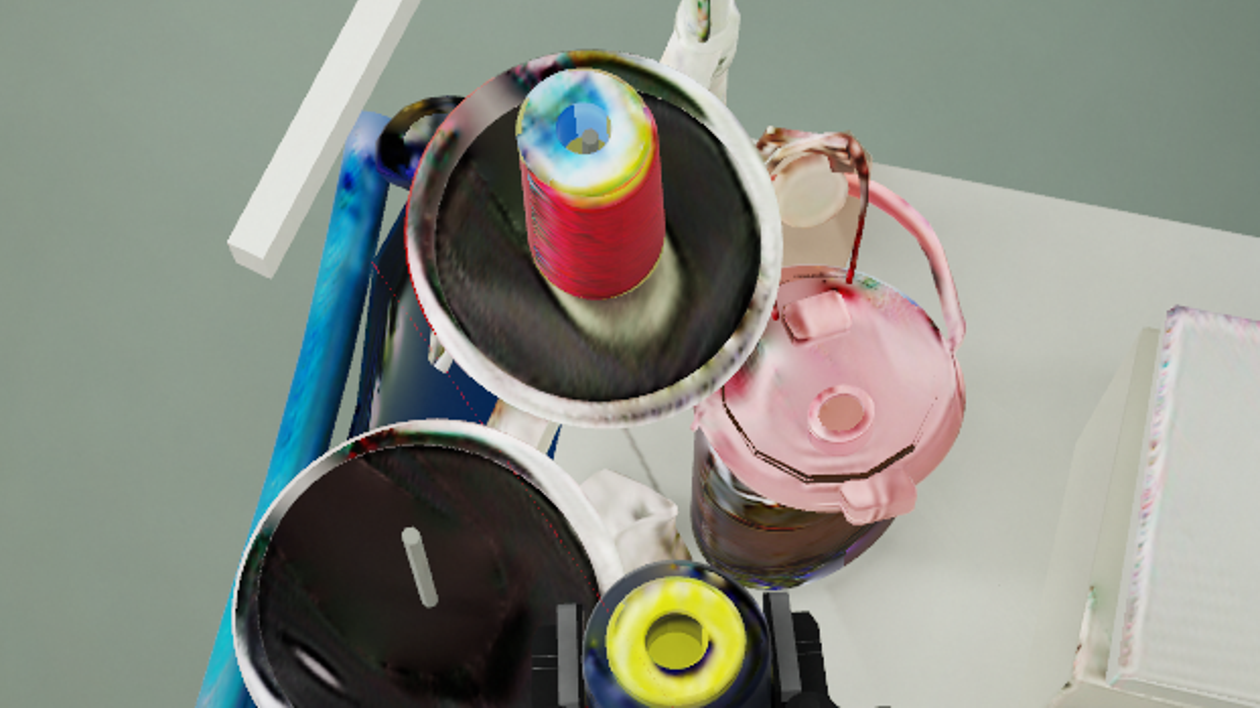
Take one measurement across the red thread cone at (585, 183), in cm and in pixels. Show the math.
Physical size ≈ 4.2 cm
Endpoints: (523, 191), (661, 175)
Apparent size = √((661 - 523)² + (191 - 175)²) = 139 px
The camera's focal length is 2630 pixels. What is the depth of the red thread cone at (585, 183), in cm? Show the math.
Distance from the camera = focal length · physical size / apparent size = 2630 · 4.2 / 139 = 79.5 cm
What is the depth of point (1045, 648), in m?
1.009
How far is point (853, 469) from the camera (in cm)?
96.5
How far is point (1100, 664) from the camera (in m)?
0.913
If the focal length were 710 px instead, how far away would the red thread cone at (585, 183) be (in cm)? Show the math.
Distance from the camera = focal length · physical size / apparent size = 710 · 4.2 / 139 = 21.5 cm
